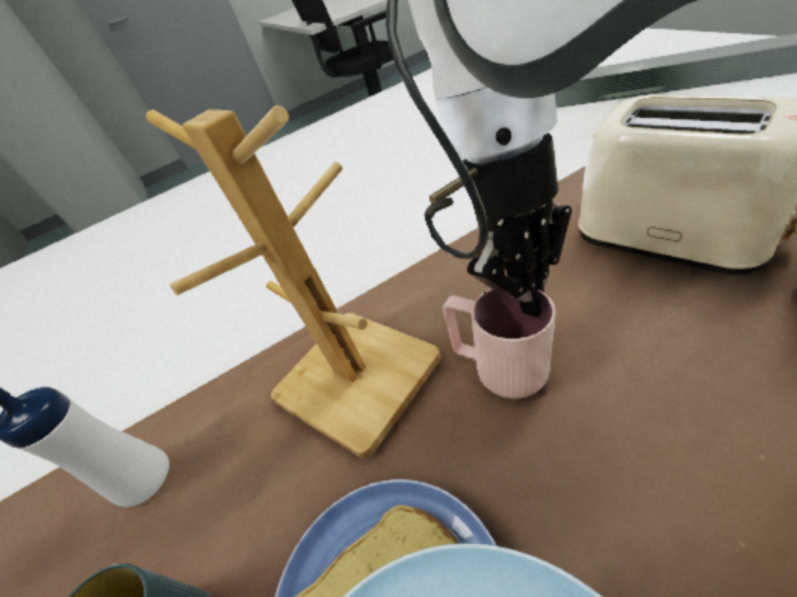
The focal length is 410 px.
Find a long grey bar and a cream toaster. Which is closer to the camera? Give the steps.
Long grey bar: pixel (784, 49), depth ≈ 76.6 cm
Cream toaster: pixel (725, 180), depth ≈ 43.4 cm
Compare the depths: 43.4 < 76.6
Answer: cream toaster
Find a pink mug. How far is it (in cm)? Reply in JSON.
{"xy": [514, 334], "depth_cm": 47.9}
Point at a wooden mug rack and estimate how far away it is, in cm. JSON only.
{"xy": [351, 407], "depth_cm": 47.3}
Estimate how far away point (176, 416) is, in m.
0.546
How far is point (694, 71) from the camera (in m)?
0.820
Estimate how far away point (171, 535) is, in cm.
43.2
